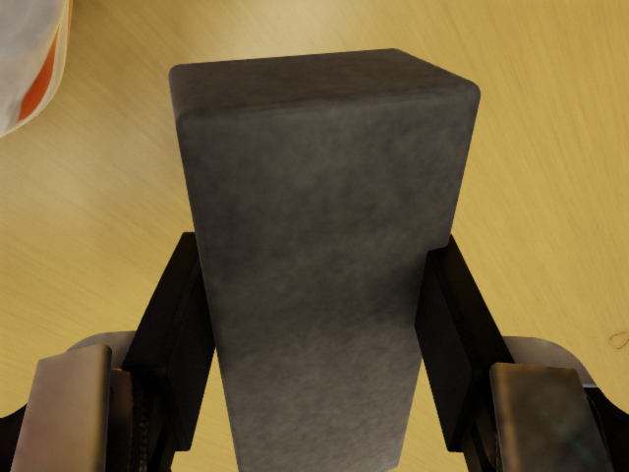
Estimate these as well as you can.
The vector from the spot at x=114, y=417 to the dark gray eraser at x=272, y=148 has a length of 4.1 cm.
Out of the spot at x=428, y=125 and the spot at x=519, y=81, the one further from the camera is the spot at x=519, y=81.
Weighing the spot at x=117, y=270 against the spot at x=315, y=254 for camera distance, the nearer is the spot at x=315, y=254.
The z-distance from the camera to the dark gray eraser at x=272, y=148 is 6.4 cm.
Relative to the camera, the spot at x=596, y=389 sits at a depth of 6.3 cm.
